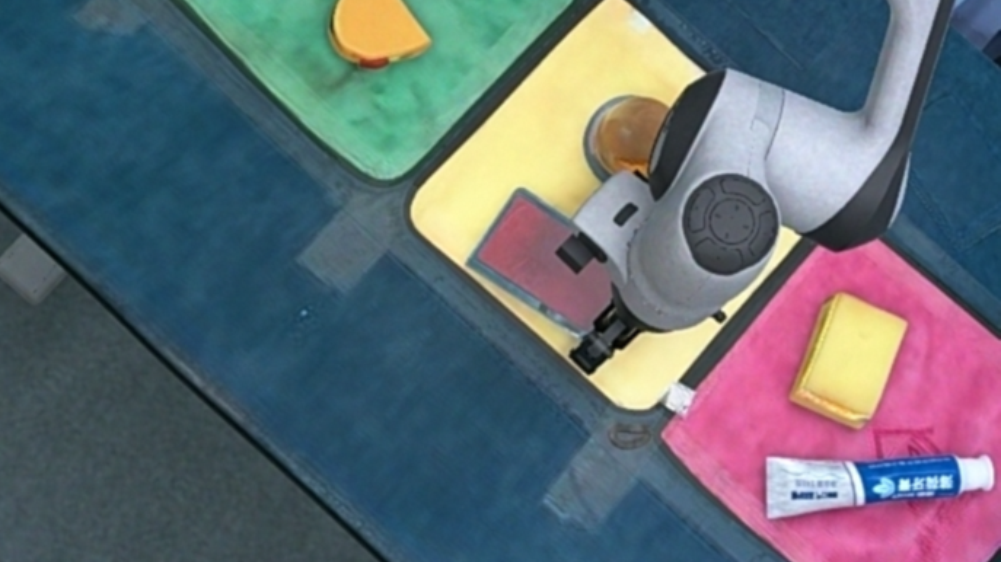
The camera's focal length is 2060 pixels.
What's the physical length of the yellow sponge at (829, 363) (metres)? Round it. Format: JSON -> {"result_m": 0.1}
